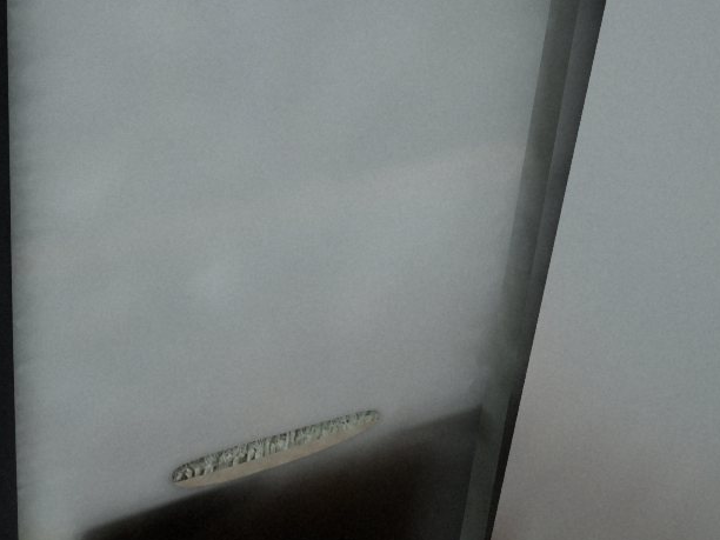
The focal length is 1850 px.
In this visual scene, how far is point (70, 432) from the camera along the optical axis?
124.60 inches

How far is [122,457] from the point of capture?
3.27 m

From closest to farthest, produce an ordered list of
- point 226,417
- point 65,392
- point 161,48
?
point 161,48 < point 65,392 < point 226,417

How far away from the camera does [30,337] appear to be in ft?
9.79

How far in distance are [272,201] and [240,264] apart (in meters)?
0.13

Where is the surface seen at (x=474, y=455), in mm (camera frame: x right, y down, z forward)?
(236, 383, 3808)

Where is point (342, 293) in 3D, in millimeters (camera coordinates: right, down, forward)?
(-30, 42, 3305)

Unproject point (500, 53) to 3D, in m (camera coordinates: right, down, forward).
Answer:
(0.239, -0.368, 3.141)

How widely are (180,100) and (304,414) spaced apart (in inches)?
32.43

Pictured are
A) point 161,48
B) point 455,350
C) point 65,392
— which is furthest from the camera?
point 455,350

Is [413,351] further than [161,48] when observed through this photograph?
Yes

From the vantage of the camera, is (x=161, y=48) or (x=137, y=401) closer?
(x=161, y=48)

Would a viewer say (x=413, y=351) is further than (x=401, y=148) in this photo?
Yes

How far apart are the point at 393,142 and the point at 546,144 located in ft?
0.97

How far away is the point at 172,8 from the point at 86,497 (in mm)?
985

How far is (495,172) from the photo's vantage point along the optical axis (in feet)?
10.88

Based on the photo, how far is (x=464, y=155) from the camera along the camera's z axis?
10.659ft

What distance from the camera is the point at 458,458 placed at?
12.426 feet

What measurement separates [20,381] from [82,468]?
0.27 meters

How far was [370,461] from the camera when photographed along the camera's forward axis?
11.954ft

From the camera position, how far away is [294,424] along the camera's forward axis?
3456mm

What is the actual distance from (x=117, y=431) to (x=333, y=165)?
606mm

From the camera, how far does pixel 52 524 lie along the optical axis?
3282 mm
